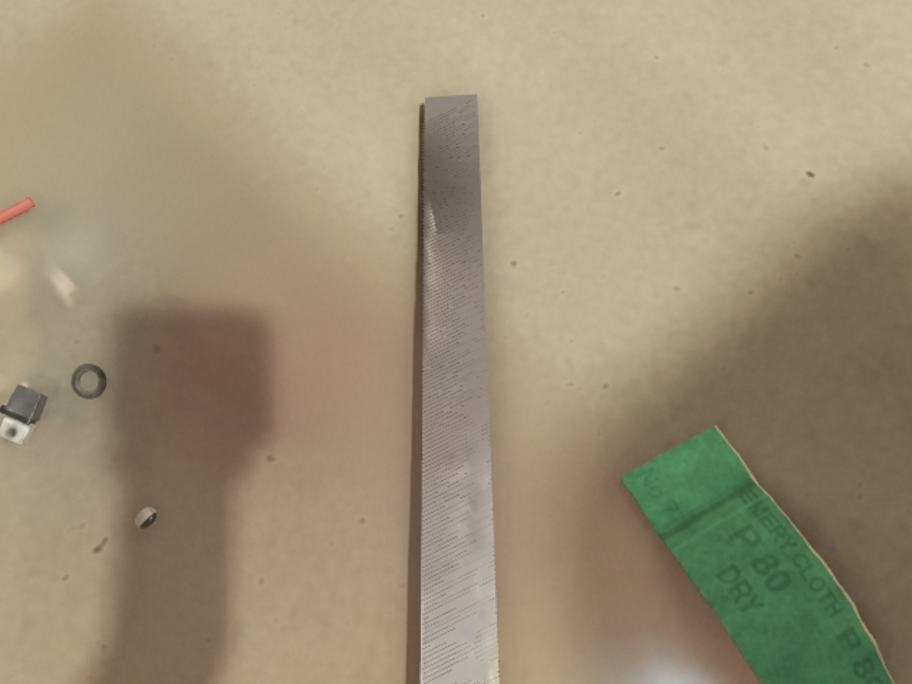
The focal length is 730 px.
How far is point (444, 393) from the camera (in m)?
0.24
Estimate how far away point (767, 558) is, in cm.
22.6
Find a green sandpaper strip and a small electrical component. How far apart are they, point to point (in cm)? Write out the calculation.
Green sandpaper strip: pixel (784, 615), depth ≈ 22.1 cm
Small electrical component: pixel (30, 411), depth ≈ 25.0 cm
Gap in the image plane ≈ 25.2 cm
Depth gap = 25.0 - 22.1 = 2.9 cm
Total distance = sqrt(gap in the image plane^2 + depth gap^2) = sqrt(25.2^2 + 2.9^2) = 25.4 cm
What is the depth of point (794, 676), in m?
0.22
